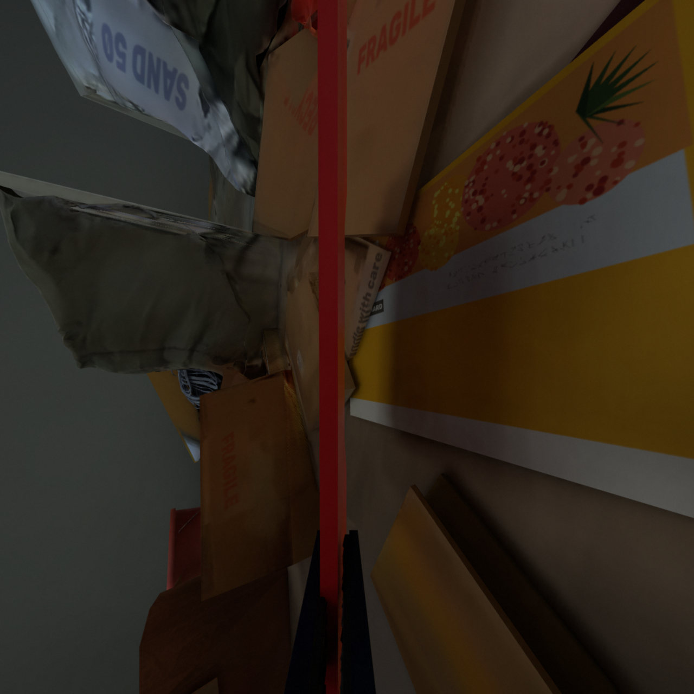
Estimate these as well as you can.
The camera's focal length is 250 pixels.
How far does the white sack at [114, 49] lie from the point of view of this shot, in mm? Number only.
668
How far does the big grey sack at [108, 287] lie from the point of view of this shot, in mm? Number only.
585
How far does the small brown carton at [456, 565] lie from the point of view of this shot, in mm? Number only.
214
